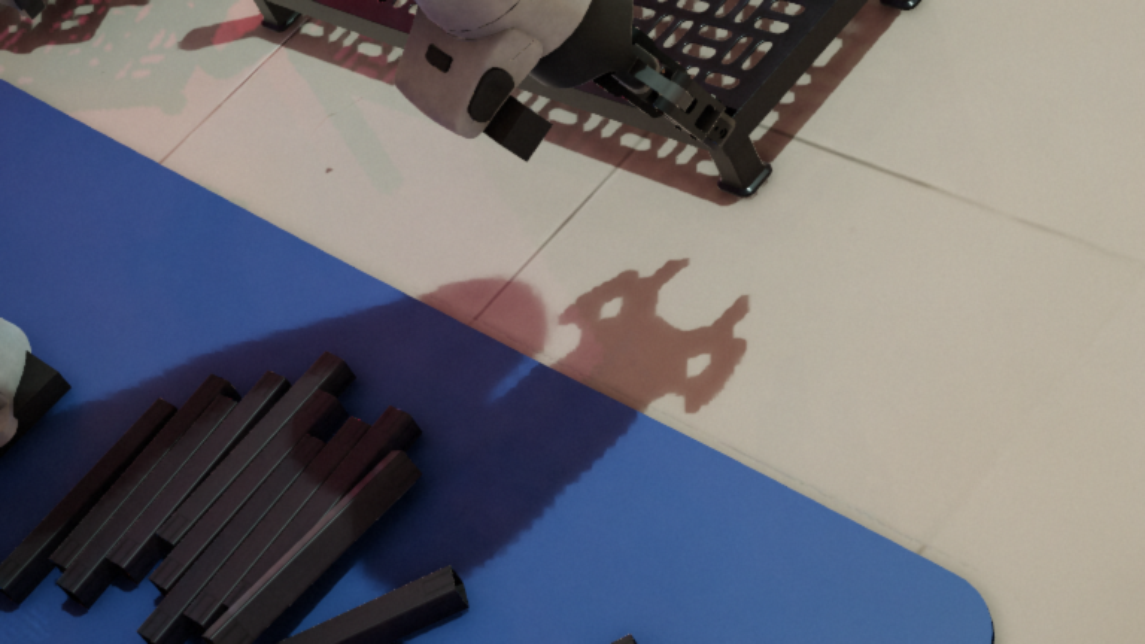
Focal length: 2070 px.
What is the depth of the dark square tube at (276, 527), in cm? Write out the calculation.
Physical size: about 17.0 cm
Edges: (193, 625), (365, 423)
Apparent size = sqrt((365 - 193)^2 + (625 - 423)^2) = 265 px
Distance from the camera = focal length * physical size / apparent size = 2070 * 17.0 / 265 = 132.8 cm
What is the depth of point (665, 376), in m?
1.32
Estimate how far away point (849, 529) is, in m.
1.18
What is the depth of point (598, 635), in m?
1.20
